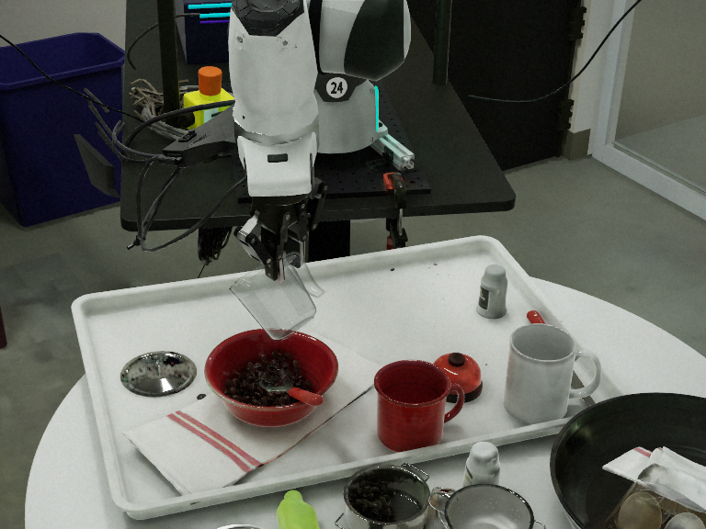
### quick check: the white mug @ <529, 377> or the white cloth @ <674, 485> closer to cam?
the white cloth

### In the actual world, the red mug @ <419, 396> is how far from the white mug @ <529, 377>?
0.14 meters

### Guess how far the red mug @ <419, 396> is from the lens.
1.40 meters

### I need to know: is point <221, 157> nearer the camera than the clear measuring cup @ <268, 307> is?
no

